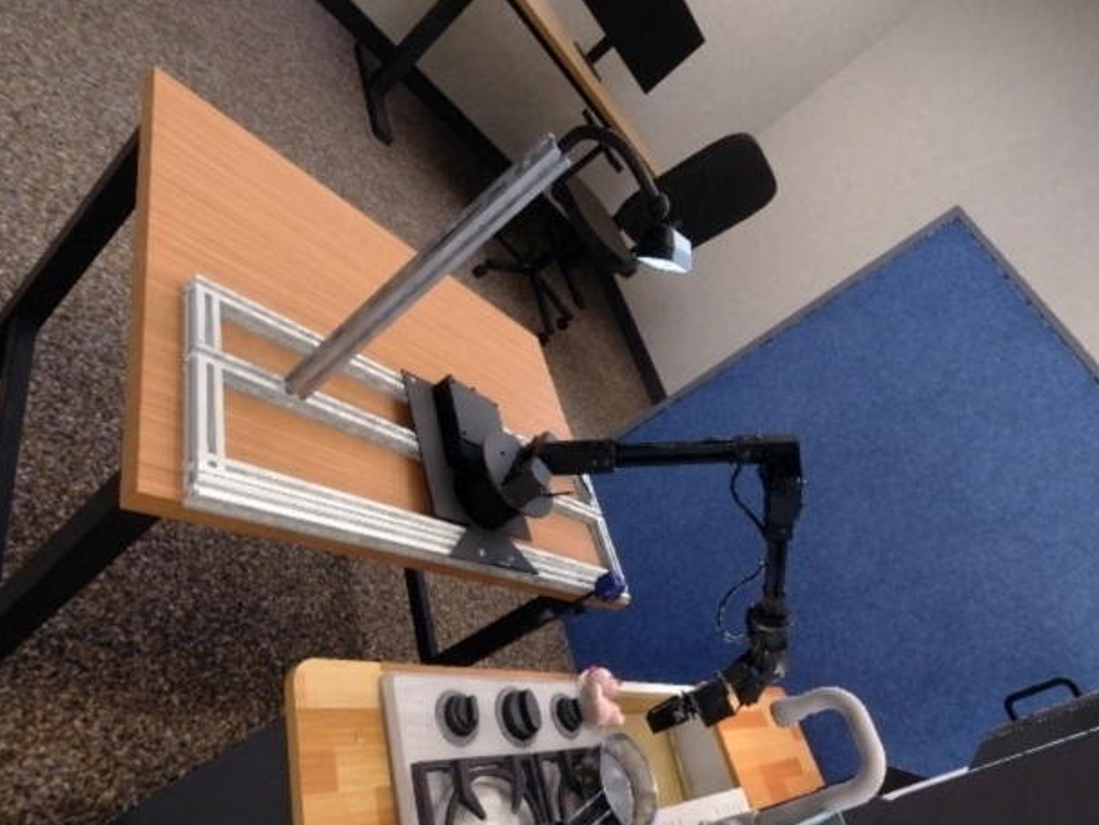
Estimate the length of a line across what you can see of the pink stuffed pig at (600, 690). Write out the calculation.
True size ≈ 6.0 cm
Edge pixels: (599, 669), (602, 725)
Apparent size = √((602 - 599)² + (725 - 669)²) = 56 px
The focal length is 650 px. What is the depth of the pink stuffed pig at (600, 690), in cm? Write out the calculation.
Distance from the camera = focal length · true size / apparent size = 650 · 6.0 / 56 = 69.6 cm
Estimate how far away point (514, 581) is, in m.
0.776
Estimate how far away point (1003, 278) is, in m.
1.366
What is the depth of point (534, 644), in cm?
164.9
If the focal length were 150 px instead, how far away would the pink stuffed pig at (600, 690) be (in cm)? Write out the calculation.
Distance from the camera = focal length · true size / apparent size = 150 · 6.0 / 56 = 16.1 cm
